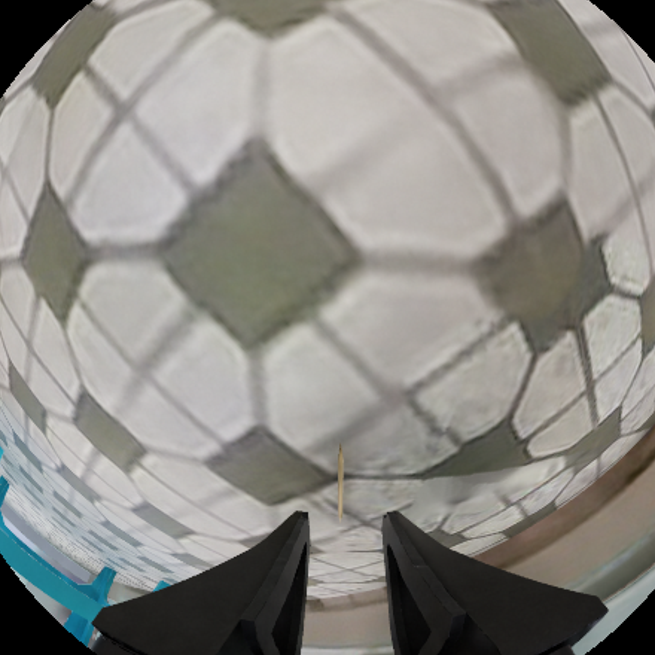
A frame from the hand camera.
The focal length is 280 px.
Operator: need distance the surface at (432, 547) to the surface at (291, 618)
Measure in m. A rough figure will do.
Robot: 0.05
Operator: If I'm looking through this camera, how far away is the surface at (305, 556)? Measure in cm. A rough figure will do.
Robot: 7
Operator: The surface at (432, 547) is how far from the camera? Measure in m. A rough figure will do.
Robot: 0.05
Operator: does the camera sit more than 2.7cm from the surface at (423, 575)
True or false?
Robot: true
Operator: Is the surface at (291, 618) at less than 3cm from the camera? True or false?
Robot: false
